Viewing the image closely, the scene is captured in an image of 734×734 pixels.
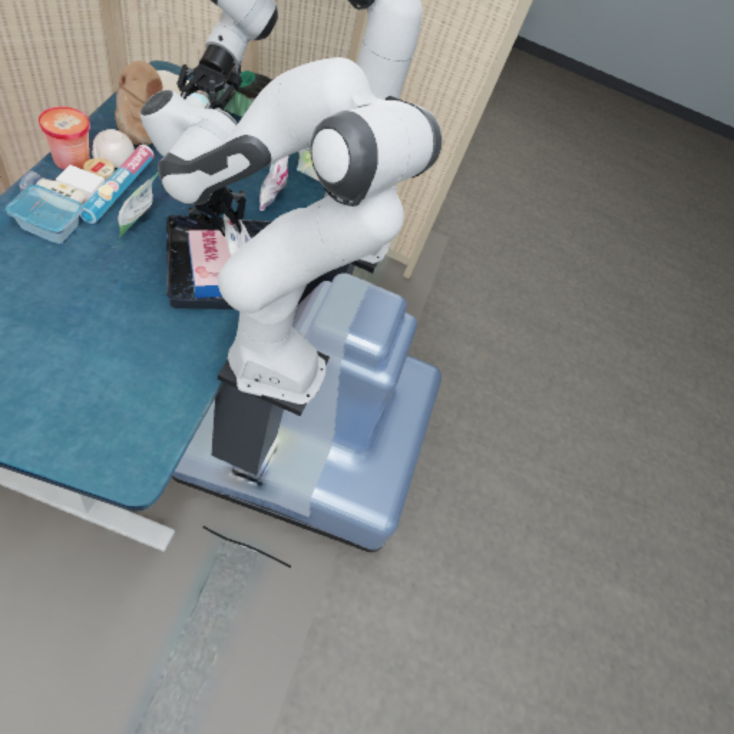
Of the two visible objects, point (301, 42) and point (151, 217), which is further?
point (301, 42)

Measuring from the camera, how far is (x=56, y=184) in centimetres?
144.6

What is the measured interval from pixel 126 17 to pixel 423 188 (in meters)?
1.187

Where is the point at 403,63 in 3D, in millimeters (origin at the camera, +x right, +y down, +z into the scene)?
(75, -625, 1210)

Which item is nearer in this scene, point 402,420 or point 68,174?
point 68,174

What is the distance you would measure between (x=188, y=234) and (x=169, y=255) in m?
0.105

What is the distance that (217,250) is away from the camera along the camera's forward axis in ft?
4.748

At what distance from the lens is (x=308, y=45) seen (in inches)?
79.45

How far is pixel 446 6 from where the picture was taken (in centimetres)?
184.2

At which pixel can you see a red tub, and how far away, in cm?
(68, 149), 148.4 cm

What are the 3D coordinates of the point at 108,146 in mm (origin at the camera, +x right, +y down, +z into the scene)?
(-686, -584, 1557)

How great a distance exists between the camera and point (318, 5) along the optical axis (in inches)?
75.30

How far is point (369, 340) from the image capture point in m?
1.433

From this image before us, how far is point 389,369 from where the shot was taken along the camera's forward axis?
58.78 inches

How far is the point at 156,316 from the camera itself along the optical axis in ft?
4.462

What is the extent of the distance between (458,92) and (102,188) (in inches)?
48.36

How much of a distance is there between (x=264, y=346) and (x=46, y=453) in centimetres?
46.3

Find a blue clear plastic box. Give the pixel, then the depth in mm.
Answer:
(72, 225), 1412 mm
